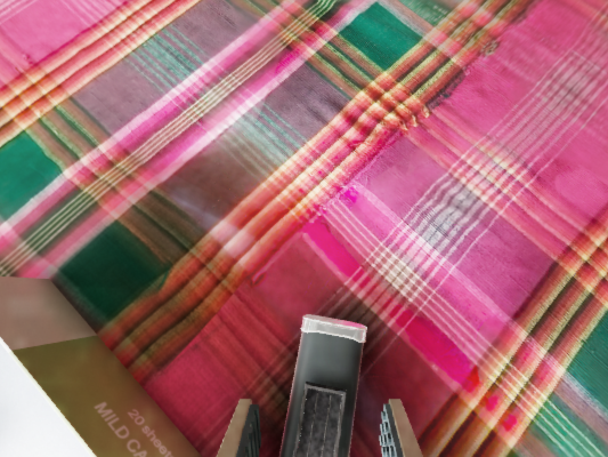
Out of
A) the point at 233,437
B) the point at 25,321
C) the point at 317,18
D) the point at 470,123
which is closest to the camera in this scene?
the point at 233,437

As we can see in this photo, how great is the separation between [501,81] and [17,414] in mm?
289

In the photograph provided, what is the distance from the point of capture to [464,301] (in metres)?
0.129

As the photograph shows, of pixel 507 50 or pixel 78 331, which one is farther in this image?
pixel 507 50

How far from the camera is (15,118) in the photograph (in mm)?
167

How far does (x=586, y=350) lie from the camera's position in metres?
0.122

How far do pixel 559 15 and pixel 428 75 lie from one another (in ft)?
0.311

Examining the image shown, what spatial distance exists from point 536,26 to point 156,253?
252 millimetres

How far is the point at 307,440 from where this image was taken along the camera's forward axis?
10.2 cm

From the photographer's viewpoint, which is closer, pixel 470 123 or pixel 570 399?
pixel 570 399

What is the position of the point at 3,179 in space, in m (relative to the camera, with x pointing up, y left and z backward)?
(0.025, 0.156, -0.158)

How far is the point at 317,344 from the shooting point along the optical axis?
0.109 metres

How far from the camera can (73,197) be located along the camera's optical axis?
15.3cm

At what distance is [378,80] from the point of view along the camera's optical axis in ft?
0.521

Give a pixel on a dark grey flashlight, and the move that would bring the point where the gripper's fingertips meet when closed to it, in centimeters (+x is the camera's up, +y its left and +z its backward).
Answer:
(335, 381), offset (1.5, -0.6, 0.3)

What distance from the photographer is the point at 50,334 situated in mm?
118

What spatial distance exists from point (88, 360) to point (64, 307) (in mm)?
31

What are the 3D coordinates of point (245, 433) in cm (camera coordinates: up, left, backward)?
(-6.8, 1.9, -9.5)
